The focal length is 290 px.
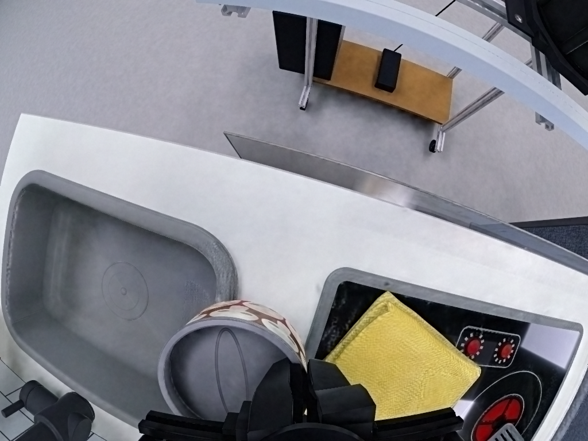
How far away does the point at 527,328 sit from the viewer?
0.17m

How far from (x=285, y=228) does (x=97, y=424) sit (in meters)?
0.26

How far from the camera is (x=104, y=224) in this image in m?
0.25

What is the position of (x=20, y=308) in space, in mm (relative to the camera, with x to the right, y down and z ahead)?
(-287, 92, 194)

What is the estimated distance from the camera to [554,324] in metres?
0.17

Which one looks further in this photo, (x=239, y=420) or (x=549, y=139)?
(x=549, y=139)

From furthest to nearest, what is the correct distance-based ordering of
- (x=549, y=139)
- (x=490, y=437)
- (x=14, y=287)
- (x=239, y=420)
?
(x=549, y=139) → (x=14, y=287) → (x=490, y=437) → (x=239, y=420)

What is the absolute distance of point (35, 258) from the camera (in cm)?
21.5

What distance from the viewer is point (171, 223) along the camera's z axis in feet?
0.57

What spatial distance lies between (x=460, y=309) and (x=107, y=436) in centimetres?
32.3

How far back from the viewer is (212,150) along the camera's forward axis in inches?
34.18

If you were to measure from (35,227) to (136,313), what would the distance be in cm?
14.2

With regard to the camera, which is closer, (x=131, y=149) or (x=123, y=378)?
(x=131, y=149)

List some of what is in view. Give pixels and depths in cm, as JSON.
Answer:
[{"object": "tap lever", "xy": [31, 386], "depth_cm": 14.6}, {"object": "spatula", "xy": [505, 425], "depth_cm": 16.0}]

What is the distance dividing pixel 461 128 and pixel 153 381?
1.08m

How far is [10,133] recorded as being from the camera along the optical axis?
0.89 m

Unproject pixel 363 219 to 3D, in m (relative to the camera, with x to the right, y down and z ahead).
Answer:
(0.043, -0.001, 0.176)

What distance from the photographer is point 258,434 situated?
5.5cm
